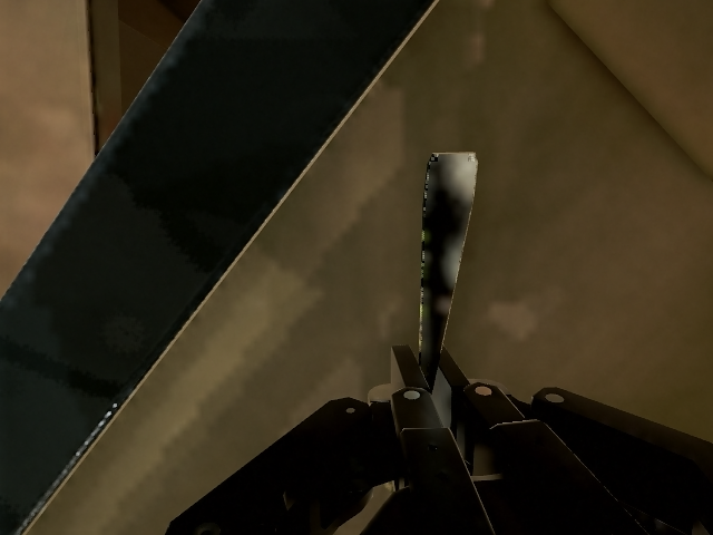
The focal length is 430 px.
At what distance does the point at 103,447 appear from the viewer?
0.658 ft

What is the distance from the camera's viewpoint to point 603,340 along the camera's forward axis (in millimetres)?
203

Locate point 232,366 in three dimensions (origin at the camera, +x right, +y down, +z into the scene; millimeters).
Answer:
(-56, 45, 194)

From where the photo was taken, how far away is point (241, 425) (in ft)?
0.664

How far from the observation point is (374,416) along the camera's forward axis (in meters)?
0.122

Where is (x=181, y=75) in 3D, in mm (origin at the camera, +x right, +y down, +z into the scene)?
(-19, -21, 46)

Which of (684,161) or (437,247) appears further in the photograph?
(684,161)

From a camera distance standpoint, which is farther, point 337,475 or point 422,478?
point 337,475

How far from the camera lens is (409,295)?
191 mm

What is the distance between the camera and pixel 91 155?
0.171 m

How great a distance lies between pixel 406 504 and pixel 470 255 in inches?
4.77

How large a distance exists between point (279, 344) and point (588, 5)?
0.176 metres

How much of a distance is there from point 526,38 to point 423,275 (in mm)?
108

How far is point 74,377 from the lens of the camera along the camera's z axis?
54mm

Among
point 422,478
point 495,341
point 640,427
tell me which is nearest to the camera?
point 422,478

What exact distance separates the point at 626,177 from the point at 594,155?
0.060 feet

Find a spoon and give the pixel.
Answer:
[435,292]

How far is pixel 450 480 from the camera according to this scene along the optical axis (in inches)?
3.24
